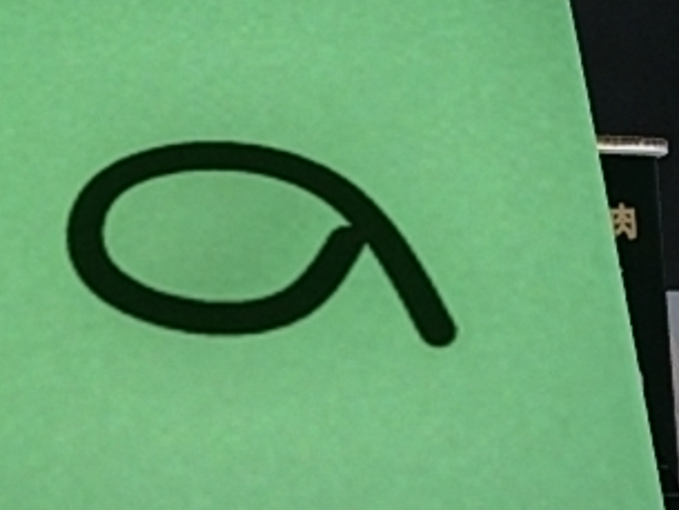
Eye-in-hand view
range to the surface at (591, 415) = 0.101 metres
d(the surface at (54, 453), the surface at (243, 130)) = 0.034 metres
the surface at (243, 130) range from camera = 0.112 metres
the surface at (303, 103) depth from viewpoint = 0.114 metres
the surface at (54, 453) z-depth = 0.095 metres
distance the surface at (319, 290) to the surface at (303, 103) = 0.019 metres
